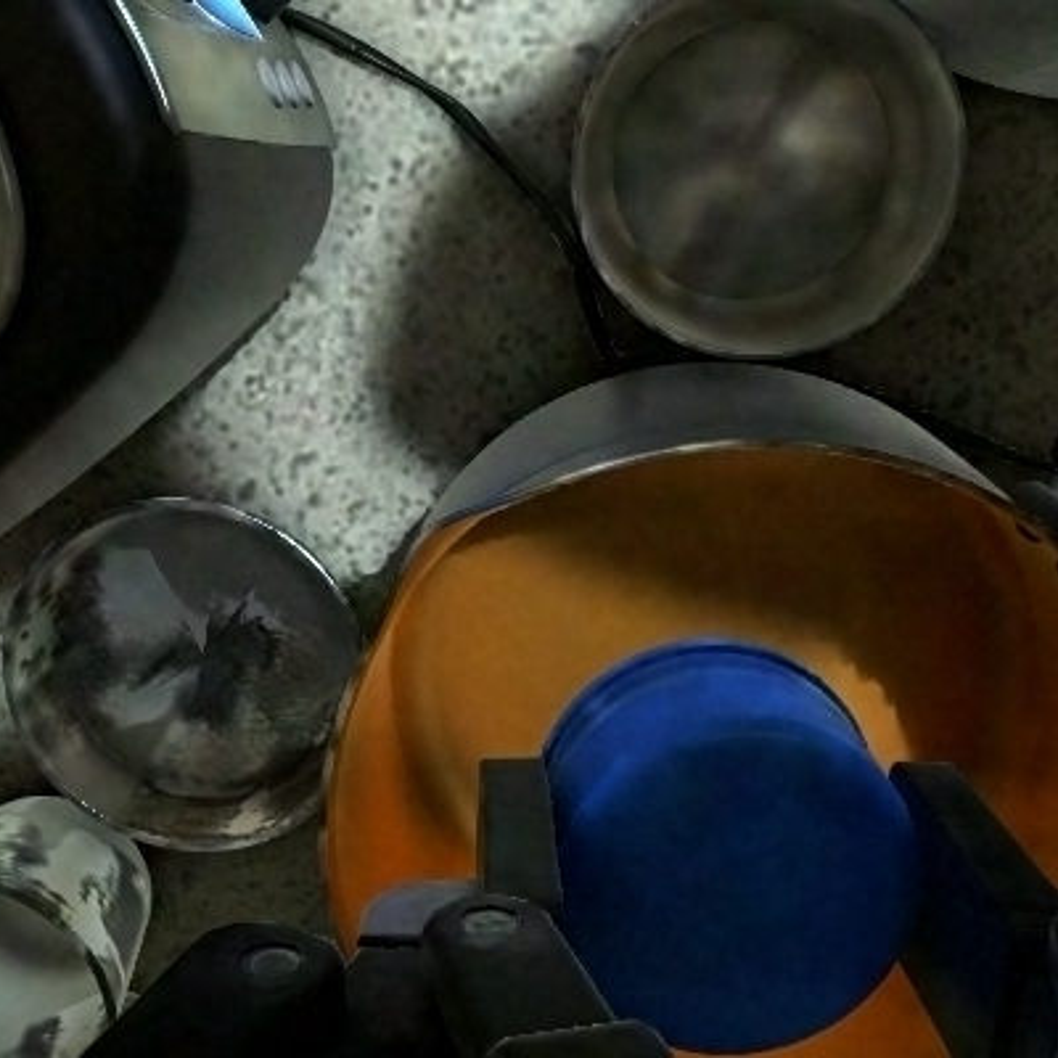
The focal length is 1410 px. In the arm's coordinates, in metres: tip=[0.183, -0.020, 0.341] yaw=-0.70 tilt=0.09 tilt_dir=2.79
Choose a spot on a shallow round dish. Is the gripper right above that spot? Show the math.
Shallow round dish: pixel (154, 646)
Where the gripper would land: (624, 389)
Offset right in the picture: about -0.164 m
Offset up in the picture: about -0.099 m
Picture right, in the arm's axes = (cos(yaw), sin(yaw)) = (cos(-0.70), sin(-0.70)) = (0.765, -0.644)
Picture up, in the arm's axes = (-sin(yaw), cos(yaw)) = (0.644, 0.765)
Move = offset right * picture right + offset up * picture up = -0.164 * (0.765, -0.644) + (-0.099) * (0.644, 0.765) = (-0.189, 0.030) m
Target = tip + move = (0.183, -0.020) + (-0.189, 0.030) = (-0.006, 0.010) m
Distance to move = sqrt((-0.189)^2 + 0.030^2) = 0.191 m
Lined up (within 0.02 m)? 0.191 >= 0.02, so no
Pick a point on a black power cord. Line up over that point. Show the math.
Black power cord: pixel (583, 294)
Where the gripper would land: (624, 389)
Offset right in the picture: about -0.015 m
Offset up in the picture: about 0.033 m
Picture right, in the arm's axes = (cos(yaw), sin(yaw)) = (cos(-0.70), sin(-0.70)) = (0.765, -0.644)
Picture up, in the arm's axes = (-sin(yaw), cos(yaw)) = (0.644, 0.765)
Move = offset right * picture right + offset up * picture up = -0.015 * (0.765, -0.644) + 0.033 * (0.644, 0.765) = (0.010, 0.035) m
Target = tip + move = (0.183, -0.020) + (0.010, 0.035) = (0.193, 0.015) m
Distance to move = sqrt(0.010^2 + 0.035^2) = 0.036 m
Lined up before the move (within 0.02 m)? 0.036 >= 0.02, so no
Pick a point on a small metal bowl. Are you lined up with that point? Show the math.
Small metal bowl: pixel (768, 239)
Where the gripper would land: (624, 389)
Offset right in the picture: about 0.043 m
Offset up in the picture: about 0.048 m
Picture right, in the arm's axes = (cos(yaw), sin(yaw)) = (cos(-0.70), sin(-0.70)) = (0.765, -0.644)
Picture up, in the arm's axes = (-sin(yaw), cos(yaw)) = (0.644, 0.765)
Move = offset right * picture right + offset up * picture up = 0.043 * (0.765, -0.644) + 0.048 * (0.644, 0.765) = (0.064, 0.009) m
Target = tip + move = (0.183, -0.020) + (0.064, 0.009) = (0.247, -0.011) m
Distance to move = sqrt(0.064^2 + 0.009^2) = 0.065 m
Lined up (within 0.02 m)? 0.065 >= 0.02, so no
